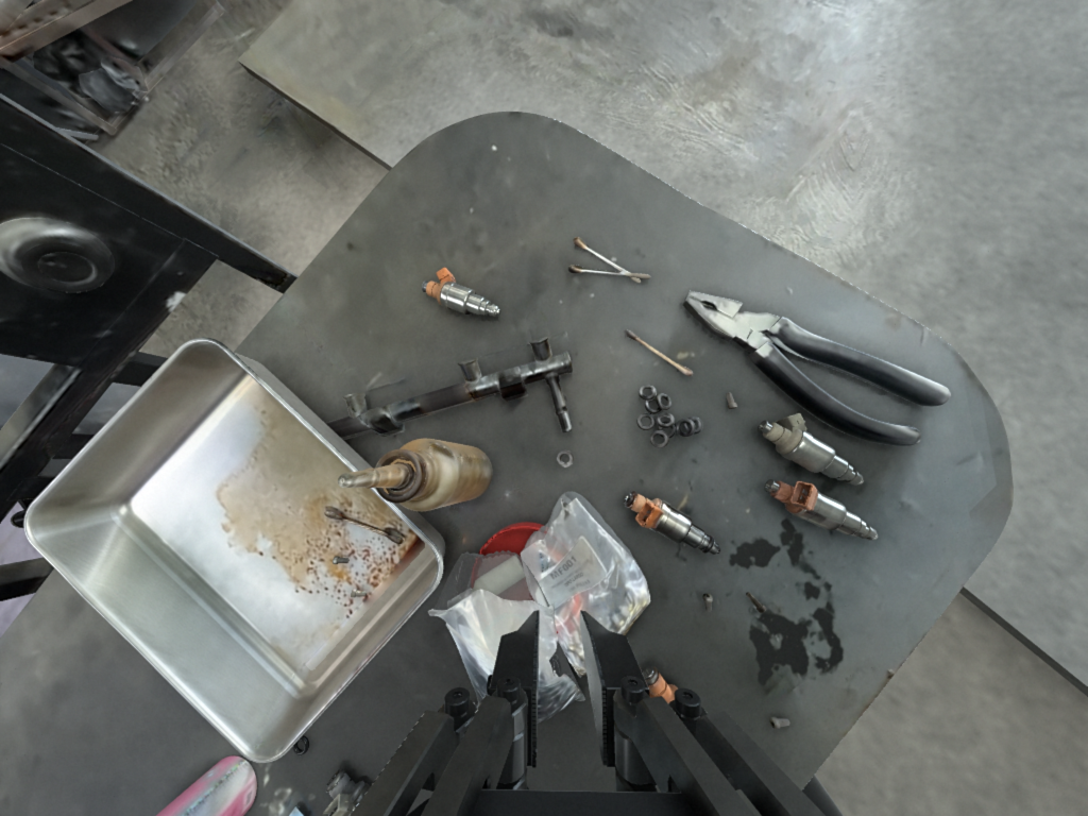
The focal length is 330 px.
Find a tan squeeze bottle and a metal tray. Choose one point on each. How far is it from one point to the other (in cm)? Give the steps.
Tan squeeze bottle: pixel (461, 462), depth ≈ 22.7 cm
Metal tray: pixel (177, 574), depth ≈ 28.9 cm
Difference in the image plane ≈ 28.2 cm
Depth difference = 28.9 − 22.7 = 6.2 cm
Straight-line distance = √(difference in the image plane² + depth difference²) = √(28.2² + 6.2²) = 28.9 cm
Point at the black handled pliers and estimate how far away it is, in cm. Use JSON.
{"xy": [893, 378], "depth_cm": 24.6}
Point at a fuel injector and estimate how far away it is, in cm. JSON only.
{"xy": [796, 497], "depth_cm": 24.1}
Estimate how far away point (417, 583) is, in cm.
28.5
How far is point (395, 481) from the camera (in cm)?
18.0
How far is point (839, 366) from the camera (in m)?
0.257
